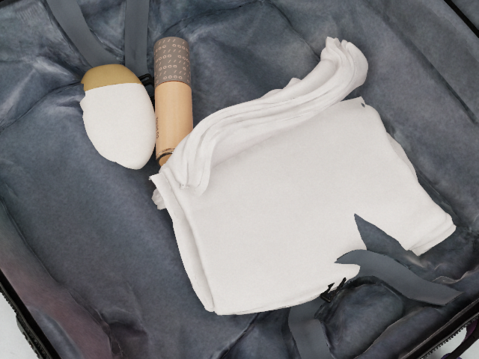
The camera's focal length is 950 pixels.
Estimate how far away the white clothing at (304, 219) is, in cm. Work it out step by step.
True size ≈ 15.8 cm
Edge pixels: (242, 103), (339, 284)
Size in the image = √((339 - 242)² + (284 - 103)²) = 205 px
Distance = focal length · true size / size in the image = 950 · 15.8 / 205 = 73.2 cm
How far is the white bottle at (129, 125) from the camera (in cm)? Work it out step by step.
True size ≈ 5.7 cm
Edge pixels: (87, 134), (155, 121)
Size in the image = √((155 - 87)² + (134 - 121)²) = 69 px
Distance = focal length · true size / size in the image = 950 · 5.7 / 69 = 78.5 cm
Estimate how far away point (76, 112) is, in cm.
78.1
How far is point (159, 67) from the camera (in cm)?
80.7
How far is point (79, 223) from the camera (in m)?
0.756
